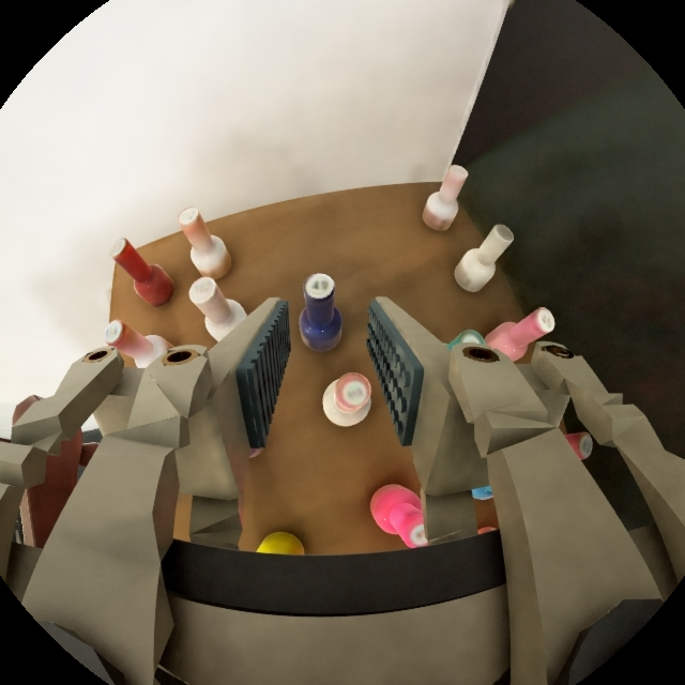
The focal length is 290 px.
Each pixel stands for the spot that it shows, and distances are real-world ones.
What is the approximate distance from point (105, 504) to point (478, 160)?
12.25 inches

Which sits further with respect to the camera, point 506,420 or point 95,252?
point 95,252

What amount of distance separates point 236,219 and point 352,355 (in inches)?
6.84

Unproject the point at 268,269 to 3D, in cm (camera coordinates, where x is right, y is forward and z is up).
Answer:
(-6.2, 22.9, 6.2)

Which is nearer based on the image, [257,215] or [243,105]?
[243,105]

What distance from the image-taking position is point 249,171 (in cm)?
21.6

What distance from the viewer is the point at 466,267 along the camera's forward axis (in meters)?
0.213

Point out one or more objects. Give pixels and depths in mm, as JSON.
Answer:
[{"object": "red bottle", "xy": [160, 289], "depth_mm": 196}, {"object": "dark blue nail polish", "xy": [333, 336], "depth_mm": 186}, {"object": "white pink nail polish", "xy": [441, 211], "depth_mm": 228}]

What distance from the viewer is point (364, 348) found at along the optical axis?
21.1 centimetres

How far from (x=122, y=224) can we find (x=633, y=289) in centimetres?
41.8

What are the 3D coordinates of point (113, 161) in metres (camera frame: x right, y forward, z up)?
(-0.184, 0.144, 0.146)

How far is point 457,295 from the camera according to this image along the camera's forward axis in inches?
9.07

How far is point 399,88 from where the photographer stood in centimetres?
16.7

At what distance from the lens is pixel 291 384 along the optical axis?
19.9 centimetres

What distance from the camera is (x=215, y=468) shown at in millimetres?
40

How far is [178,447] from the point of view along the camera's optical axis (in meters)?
0.023

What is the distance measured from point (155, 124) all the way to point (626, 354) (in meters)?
0.374

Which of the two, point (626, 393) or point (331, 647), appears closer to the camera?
point (331, 647)
